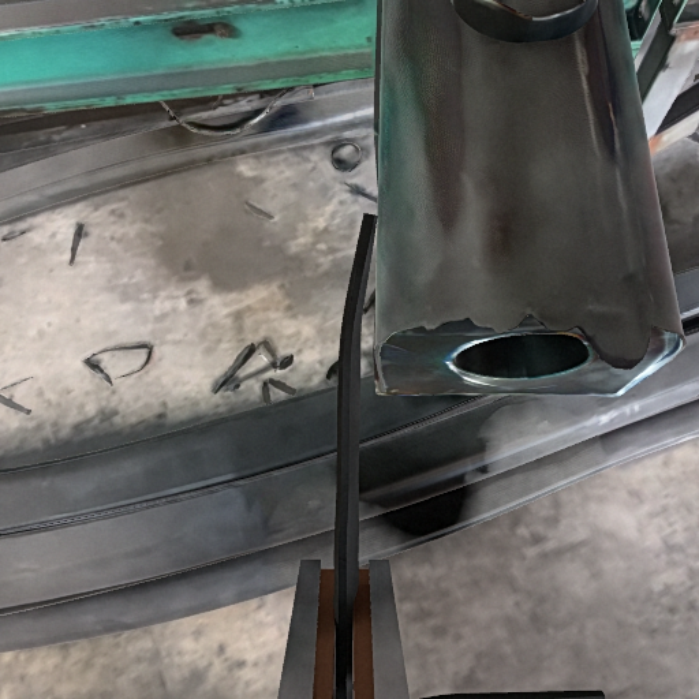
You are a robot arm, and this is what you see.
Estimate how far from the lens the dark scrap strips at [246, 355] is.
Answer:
117.2 cm
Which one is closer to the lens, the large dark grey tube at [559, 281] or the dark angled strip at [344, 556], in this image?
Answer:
the dark angled strip
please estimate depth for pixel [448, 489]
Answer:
90.2 cm
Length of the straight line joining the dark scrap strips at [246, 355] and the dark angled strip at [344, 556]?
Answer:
110.9 cm
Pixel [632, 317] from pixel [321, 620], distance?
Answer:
17.9 cm
